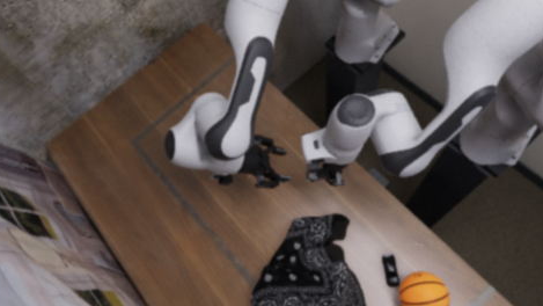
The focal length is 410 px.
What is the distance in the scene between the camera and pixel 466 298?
1.102 meters

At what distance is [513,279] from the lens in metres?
1.899

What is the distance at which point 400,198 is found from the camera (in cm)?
208.7

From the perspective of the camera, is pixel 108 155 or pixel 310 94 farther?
pixel 310 94

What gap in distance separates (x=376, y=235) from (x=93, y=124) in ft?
3.344

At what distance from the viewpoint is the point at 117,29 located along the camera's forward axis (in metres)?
1.303

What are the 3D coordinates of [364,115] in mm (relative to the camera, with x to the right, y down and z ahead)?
(174, -72, 789)

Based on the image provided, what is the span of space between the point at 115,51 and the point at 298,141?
68.5 cm

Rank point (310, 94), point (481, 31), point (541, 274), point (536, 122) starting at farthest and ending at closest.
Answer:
point (310, 94) > point (541, 274) > point (536, 122) > point (481, 31)

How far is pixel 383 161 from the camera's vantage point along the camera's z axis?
0.835m

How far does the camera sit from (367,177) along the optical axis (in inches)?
49.18

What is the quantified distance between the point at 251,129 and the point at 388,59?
164.7 cm

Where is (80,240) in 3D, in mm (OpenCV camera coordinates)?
(-549, 251, 1162)

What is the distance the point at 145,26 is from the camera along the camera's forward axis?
1371 millimetres

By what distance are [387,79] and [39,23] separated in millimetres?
1784

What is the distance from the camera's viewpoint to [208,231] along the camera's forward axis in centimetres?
124.4

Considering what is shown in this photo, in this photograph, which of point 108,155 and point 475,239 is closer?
point 108,155

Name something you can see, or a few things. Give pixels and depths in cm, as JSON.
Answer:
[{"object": "black bandana", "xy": [303, 288], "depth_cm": 111.1}, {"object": "black toy car", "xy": [391, 267], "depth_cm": 112.7}, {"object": "orange ball", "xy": [418, 301], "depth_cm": 101.1}]
